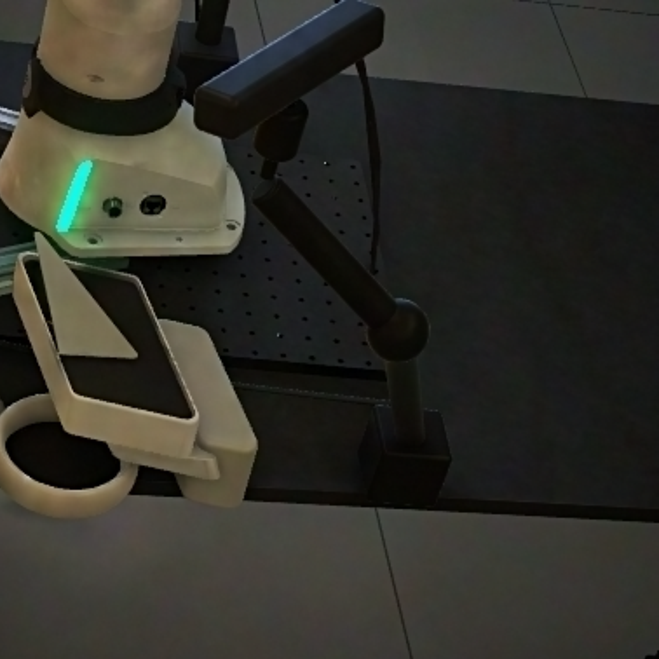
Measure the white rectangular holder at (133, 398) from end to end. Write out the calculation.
Real size ~ 22.7 cm
Endpoints: (17, 307), (257, 441)
Size in the image = sqrt((257 - 17)**2 + (441 - 307)**2) = 275 px
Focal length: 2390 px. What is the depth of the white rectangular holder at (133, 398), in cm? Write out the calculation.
Distance from the camera = focal length * real size / size in the image = 2390 * 22.7 / 275 = 197.3 cm
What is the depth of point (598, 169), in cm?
238.9
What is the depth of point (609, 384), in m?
2.14
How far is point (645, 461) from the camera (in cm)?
207.3
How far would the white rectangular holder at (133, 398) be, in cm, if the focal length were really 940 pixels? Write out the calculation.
Distance from the camera = focal length * real size / size in the image = 940 * 22.7 / 275 = 77.6 cm
